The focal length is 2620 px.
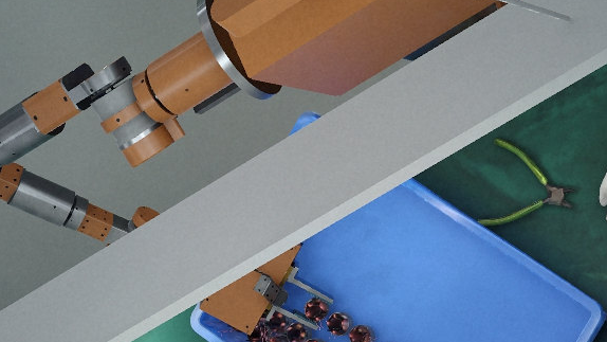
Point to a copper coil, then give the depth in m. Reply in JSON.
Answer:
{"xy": [315, 305], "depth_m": 3.949}

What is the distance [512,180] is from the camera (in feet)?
12.633

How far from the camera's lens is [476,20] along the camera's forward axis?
11.918ft

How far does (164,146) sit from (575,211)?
643mm

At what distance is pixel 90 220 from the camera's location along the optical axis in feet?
12.728

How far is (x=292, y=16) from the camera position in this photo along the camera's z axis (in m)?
3.354

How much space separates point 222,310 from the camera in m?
3.916

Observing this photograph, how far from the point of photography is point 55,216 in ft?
12.674

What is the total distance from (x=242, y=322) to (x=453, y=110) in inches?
54.75

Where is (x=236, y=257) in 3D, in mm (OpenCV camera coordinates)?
(-69, 89, 2683)

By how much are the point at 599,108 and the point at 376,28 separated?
0.523 metres

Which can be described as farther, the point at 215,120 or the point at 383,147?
the point at 215,120

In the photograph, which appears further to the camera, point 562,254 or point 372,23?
point 562,254

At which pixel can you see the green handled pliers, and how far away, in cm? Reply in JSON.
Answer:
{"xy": [557, 193], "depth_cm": 380.7}

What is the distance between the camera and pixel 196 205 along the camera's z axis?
8.890 ft

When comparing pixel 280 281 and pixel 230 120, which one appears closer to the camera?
pixel 280 281

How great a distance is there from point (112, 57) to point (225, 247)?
2419 millimetres

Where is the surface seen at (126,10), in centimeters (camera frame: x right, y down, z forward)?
(-34.2, -31.0, 506.6)

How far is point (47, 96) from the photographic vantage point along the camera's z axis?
3.592 m
